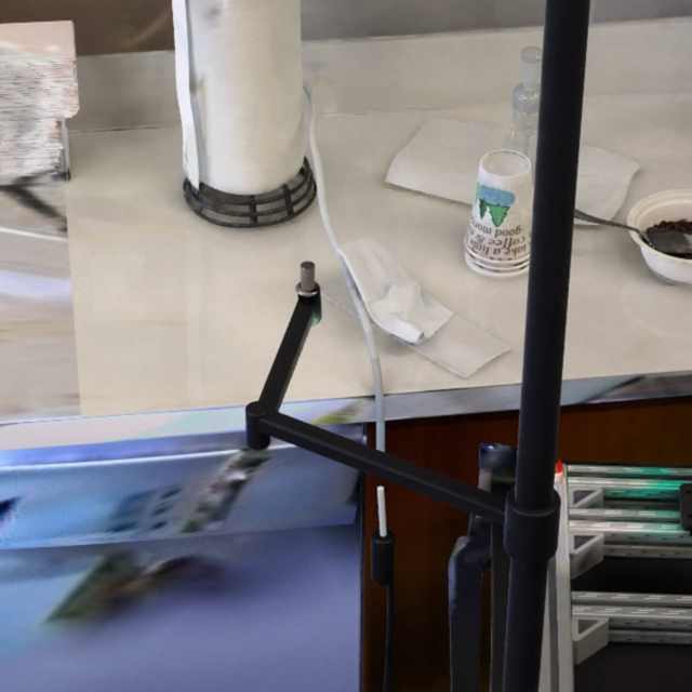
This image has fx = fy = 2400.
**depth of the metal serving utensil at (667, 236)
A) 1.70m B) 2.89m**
B)

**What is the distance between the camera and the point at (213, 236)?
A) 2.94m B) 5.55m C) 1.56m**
A)

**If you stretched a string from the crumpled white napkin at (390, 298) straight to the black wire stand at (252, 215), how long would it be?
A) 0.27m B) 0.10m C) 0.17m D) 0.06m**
A)

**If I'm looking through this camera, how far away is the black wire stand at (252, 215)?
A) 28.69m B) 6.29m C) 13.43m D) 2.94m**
D)

